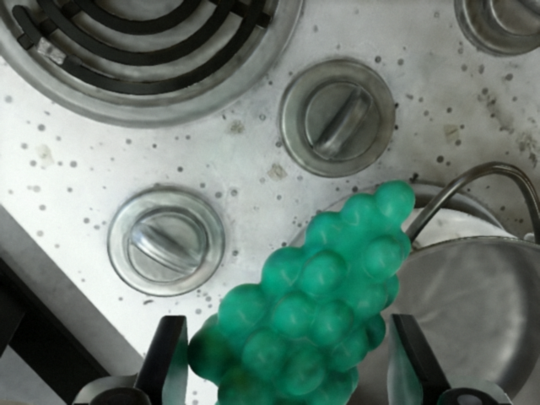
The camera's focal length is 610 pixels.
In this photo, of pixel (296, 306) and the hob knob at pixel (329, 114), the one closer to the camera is pixel (296, 306).
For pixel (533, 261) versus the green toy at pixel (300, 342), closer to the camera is the green toy at pixel (300, 342).
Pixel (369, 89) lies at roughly 11 inches from the camera.
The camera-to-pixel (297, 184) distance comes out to 11 inches.
